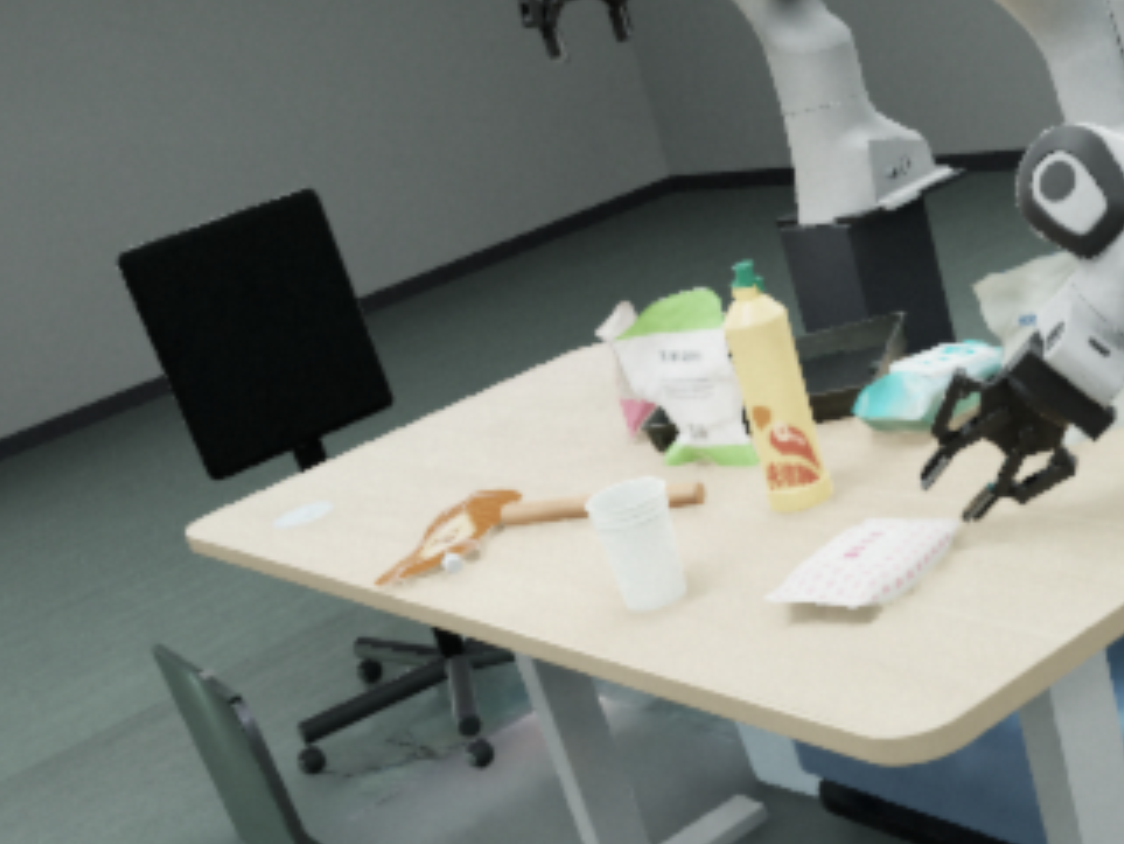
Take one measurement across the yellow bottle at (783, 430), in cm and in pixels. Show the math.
True size ≈ 21.9 cm
Opposite edges: (746, 287), (804, 511)
Apparent size = √((804 − 746)² + (511 − 287)²) = 231 px
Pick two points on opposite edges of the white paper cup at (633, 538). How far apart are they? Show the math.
True size ≈ 11.9 cm
Opposite edges: (622, 483), (648, 608)
Apparent size = √((648 − 622)² + (608 − 483)²) = 128 px
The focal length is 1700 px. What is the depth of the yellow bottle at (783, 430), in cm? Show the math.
Distance from the camera = focal length × true size / apparent size = 1700 × 21.9 / 231 = 161.2 cm
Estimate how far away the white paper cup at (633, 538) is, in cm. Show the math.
Distance from the camera = focal length × true size / apparent size = 1700 × 11.9 / 128 = 158.0 cm
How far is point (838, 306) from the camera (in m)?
2.256
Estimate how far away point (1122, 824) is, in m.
1.618
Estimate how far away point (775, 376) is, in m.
1.610
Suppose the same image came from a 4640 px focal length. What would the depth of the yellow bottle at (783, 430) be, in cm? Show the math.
Distance from the camera = focal length × true size / apparent size = 4640 × 21.9 / 231 = 439.9 cm
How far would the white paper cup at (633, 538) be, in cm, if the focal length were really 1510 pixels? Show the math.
Distance from the camera = focal length × true size / apparent size = 1510 × 11.9 / 128 = 140.4 cm
